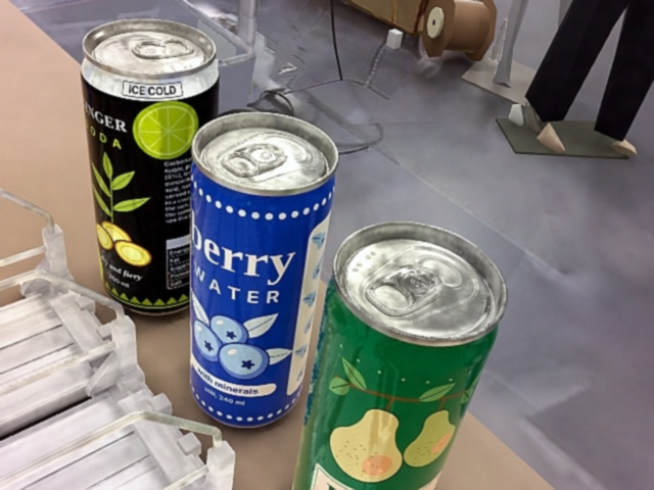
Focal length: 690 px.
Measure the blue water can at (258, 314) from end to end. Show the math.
True size ≈ 13.5 cm
Endpoints: (254, 427), (267, 112)
Size in the image = sqrt((267 - 254)^2 + (427 - 112)^2) = 315 px
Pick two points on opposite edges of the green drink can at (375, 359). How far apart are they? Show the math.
True size ≈ 5.0 cm
Endpoints: (315, 349), (480, 377)
Size in the image = sqrt((480 - 315)^2 + (377 - 349)^2) = 167 px
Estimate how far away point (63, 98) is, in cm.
51.0
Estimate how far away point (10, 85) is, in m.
0.515
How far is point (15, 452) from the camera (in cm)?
27.4
